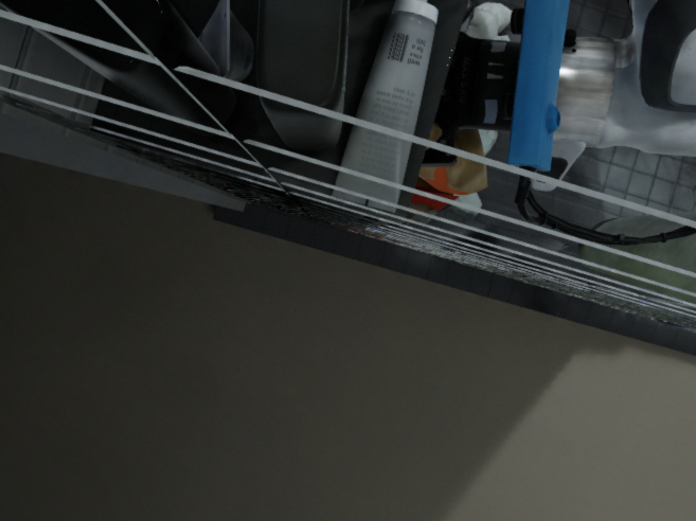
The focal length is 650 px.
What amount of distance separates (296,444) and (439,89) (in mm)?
1135

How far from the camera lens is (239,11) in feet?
1.333

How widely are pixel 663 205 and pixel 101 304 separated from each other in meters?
1.223

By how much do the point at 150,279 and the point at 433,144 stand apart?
4.480 feet

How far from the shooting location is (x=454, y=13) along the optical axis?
41.1 centimetres

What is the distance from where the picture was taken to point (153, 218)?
1383 millimetres

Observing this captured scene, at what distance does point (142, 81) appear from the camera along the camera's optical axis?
262 mm

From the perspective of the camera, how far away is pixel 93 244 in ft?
4.530

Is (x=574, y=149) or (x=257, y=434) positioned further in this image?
(x=257, y=434)

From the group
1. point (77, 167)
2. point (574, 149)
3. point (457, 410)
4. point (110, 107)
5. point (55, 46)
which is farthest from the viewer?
point (457, 410)

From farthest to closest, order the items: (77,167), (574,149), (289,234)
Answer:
(289,234)
(574,149)
(77,167)

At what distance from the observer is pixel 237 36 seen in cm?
36.0

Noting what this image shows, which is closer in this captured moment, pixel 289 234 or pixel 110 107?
pixel 110 107

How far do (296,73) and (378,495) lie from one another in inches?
51.08

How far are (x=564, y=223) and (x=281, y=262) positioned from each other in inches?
36.82

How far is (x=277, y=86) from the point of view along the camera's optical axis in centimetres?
27.3

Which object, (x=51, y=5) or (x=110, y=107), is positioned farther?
(x=110, y=107)

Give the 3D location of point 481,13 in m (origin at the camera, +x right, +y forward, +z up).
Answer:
(0.268, 1.266, 0.497)

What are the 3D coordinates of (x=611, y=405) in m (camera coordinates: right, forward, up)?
(0.585, 1.437, -0.319)

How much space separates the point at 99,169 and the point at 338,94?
268 mm

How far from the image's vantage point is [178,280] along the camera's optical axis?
54.74 inches

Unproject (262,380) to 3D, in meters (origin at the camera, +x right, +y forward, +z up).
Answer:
(-0.184, 1.406, -0.256)

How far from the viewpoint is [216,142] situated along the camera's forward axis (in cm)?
41.0
